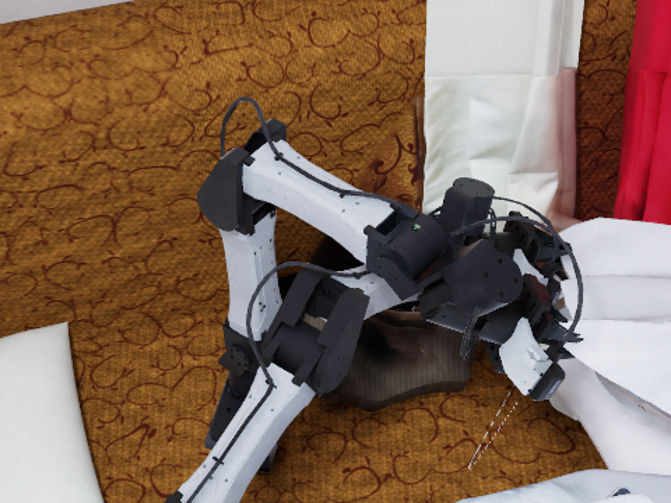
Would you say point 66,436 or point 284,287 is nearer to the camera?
point 66,436

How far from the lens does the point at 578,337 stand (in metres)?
1.744

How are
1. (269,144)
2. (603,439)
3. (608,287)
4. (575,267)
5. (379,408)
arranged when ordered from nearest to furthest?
(575,267) < (269,144) < (608,287) < (603,439) < (379,408)

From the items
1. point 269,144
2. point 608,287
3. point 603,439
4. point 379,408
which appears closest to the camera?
point 269,144

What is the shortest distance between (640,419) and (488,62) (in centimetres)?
53.9

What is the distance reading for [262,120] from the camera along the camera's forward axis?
1.773 meters

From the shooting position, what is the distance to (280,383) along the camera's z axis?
180.6 centimetres

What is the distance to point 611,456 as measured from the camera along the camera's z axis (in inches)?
82.07

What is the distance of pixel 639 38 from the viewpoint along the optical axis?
2182 millimetres

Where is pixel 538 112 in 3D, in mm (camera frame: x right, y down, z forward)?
(284, -194, 2140)

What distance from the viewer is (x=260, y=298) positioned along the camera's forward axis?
1928 millimetres

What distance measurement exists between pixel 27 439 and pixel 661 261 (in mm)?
887

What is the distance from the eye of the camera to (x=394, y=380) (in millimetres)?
2222

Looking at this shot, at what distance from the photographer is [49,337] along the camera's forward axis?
2.264m

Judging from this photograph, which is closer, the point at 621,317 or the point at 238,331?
the point at 621,317

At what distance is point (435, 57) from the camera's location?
7.073ft

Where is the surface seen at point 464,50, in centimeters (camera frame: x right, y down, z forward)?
(18.1, -28.1, 214.3)

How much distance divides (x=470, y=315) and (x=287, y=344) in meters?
0.267

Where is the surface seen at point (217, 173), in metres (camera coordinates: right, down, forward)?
(-0.136, -0.089, 1.766)

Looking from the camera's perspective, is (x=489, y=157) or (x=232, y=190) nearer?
(x=232, y=190)

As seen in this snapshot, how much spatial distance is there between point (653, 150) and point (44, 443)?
0.975m

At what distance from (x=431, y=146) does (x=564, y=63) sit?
229 mm

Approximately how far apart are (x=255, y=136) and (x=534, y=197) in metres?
0.625
